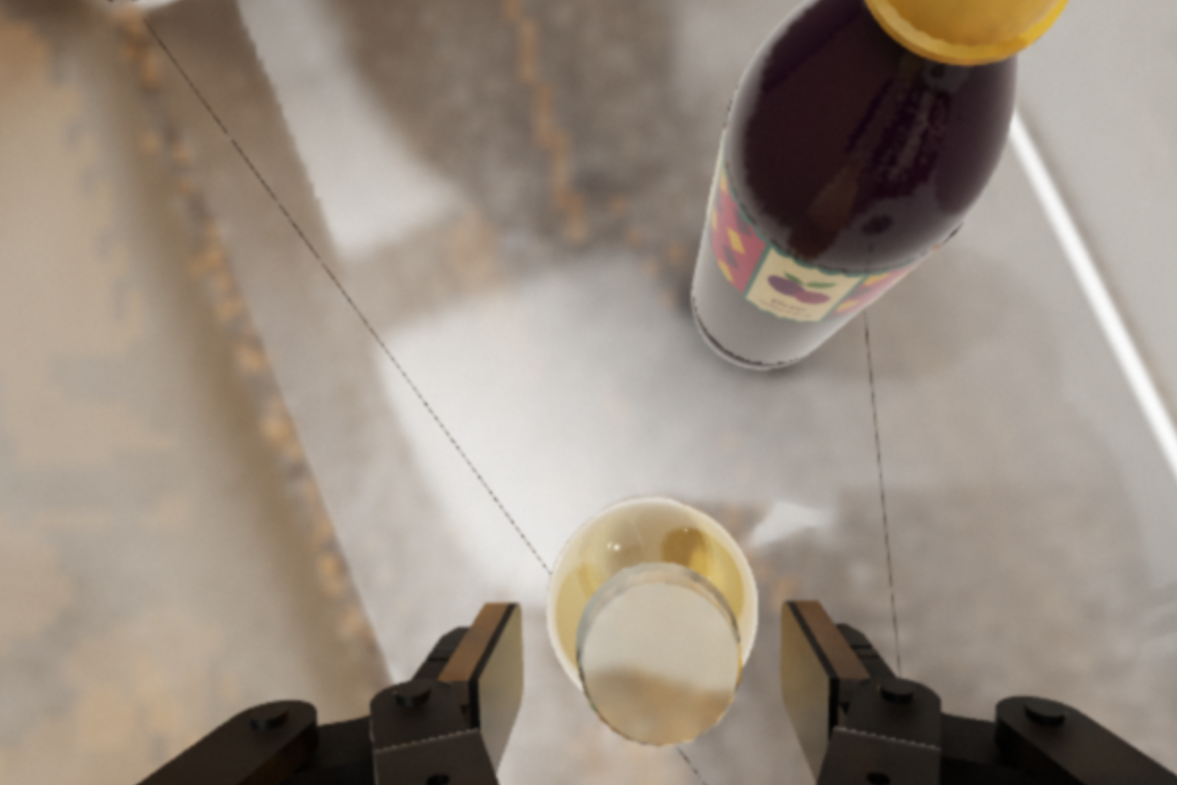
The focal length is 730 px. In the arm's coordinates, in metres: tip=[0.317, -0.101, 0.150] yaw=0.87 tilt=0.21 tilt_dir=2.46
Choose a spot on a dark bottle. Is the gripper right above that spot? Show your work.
Dark bottle: pixel (837, 205)
Spot straight below the gripper: (649, 564)
Error right in the picture ≈ 0.040 m
Error up in the picture ≈ 0.091 m
Picture right, in the arm's axes = (cos(yaw), sin(yaw)) = (cos(0.87), sin(0.87)) = (0.645, 0.764)
Picture up, in the arm's axes = (-sin(yaw), cos(yaw)) = (-0.764, 0.645)
Move = error right * picture right + error up * picture up = 0.040 * (0.645, 0.764) + 0.091 * (-0.764, 0.645) = (-0.044, 0.089) m
New position = tip + move = (0.317, -0.101) + (-0.044, 0.089) = (0.273, -0.012) m
Distance to move = sqrt((-0.044)^2 + 0.089^2) = 0.099 m
Lined up (within 0.02 m)? 0.099 >= 0.02, so no
